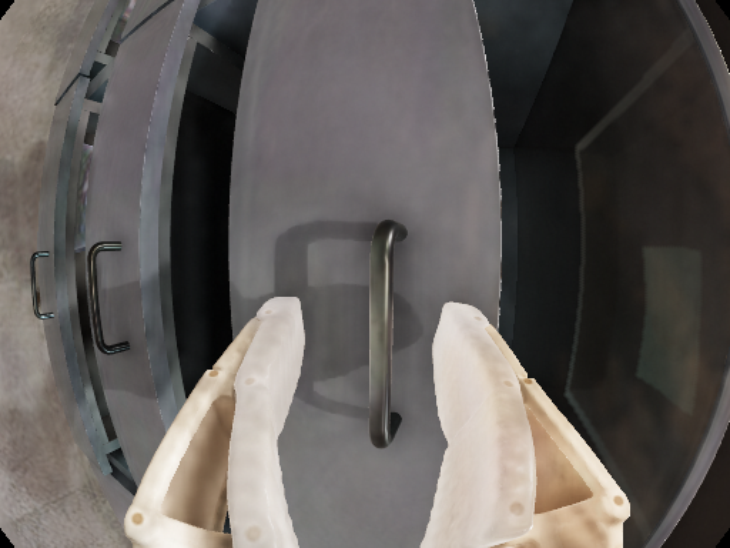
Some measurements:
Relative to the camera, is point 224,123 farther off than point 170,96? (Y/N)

Y

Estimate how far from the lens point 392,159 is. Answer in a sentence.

Looking through the camera, point 392,159 is about 12.5 centimetres away.

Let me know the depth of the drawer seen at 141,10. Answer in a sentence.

The drawer seen at 141,10 appears at a camera distance of 19.4 centimetres.

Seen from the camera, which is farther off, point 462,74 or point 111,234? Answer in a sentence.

Between point 462,74 and point 111,234, the greater distance from the camera belongs to point 111,234.

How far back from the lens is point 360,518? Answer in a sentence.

In this image, the depth of point 360,518 is roughly 14.5 centimetres.

